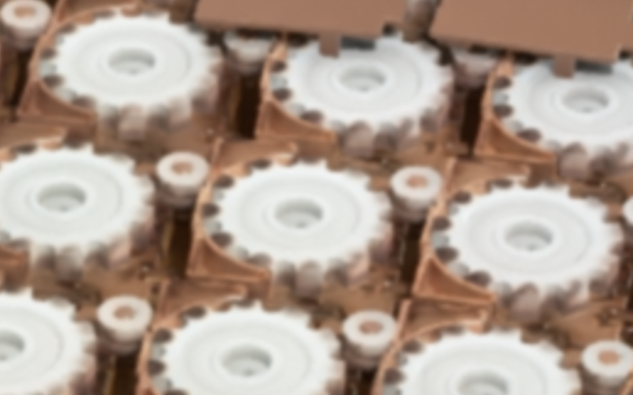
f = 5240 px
1. What is the depth value of the spot at [349, 202]?
About 4.2 feet
2. Kindly provide the distance between the spot at [55, 65] and the spot at [594, 222].
About 0.5 feet
3. Measure the spot at [180, 332] to the spot at [226, 74], straight line.
About 0.4 feet
4. Could you tell me how far apart the spot at [511, 226] and the spot at [349, 143] really are?
About 0.2 feet
5. Tell me the distance from the viewpoint to the spot at [226, 74].
About 4.4 feet
6. Report the depth value at the spot at [594, 222].
About 4.2 feet
7. Estimate how far from the lens the spot at [180, 332] is.
About 4.1 feet
